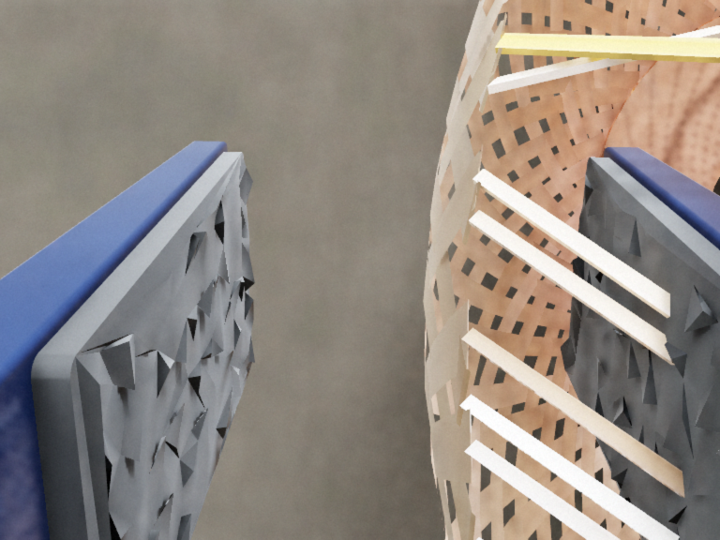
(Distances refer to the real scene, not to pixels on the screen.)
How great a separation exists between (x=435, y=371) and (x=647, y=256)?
0.090ft

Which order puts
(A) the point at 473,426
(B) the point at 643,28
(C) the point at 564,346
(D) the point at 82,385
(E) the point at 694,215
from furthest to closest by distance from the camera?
(B) the point at 643,28
(A) the point at 473,426
(C) the point at 564,346
(E) the point at 694,215
(D) the point at 82,385

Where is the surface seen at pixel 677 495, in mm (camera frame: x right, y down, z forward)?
(22, 16, 57)

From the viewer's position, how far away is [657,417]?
0.061 meters

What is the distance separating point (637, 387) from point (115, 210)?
0.044 meters

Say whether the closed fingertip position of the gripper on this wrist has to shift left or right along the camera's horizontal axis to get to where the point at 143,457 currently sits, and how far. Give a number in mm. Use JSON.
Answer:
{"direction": "left", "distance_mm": 19}

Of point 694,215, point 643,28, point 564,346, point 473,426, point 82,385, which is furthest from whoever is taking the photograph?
point 643,28

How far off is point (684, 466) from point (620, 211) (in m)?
0.025

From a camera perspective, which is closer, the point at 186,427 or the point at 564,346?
the point at 186,427

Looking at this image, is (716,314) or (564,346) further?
(564,346)

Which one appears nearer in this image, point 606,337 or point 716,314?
point 716,314

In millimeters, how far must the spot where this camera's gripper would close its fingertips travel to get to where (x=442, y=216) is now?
7

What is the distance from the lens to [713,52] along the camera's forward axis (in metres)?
0.063

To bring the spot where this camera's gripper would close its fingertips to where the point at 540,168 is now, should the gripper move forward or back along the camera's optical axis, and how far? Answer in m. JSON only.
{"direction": "forward", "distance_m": 0.080}

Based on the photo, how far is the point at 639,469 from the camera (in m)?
0.065

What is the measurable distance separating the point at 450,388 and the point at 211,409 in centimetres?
6.9

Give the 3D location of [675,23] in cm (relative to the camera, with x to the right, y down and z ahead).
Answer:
(7.0, -5.5, 17.8)

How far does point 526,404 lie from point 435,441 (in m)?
0.081

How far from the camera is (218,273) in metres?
0.073

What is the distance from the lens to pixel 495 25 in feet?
0.441

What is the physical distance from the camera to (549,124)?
16.9cm

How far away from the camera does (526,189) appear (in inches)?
6.57

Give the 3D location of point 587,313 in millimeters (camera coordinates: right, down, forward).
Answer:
(23, 5, 83)

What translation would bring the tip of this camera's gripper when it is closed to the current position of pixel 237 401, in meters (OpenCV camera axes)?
(-0.018, 0.014, -0.007)

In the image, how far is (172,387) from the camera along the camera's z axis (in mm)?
58

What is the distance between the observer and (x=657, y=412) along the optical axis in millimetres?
61

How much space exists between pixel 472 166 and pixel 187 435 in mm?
33
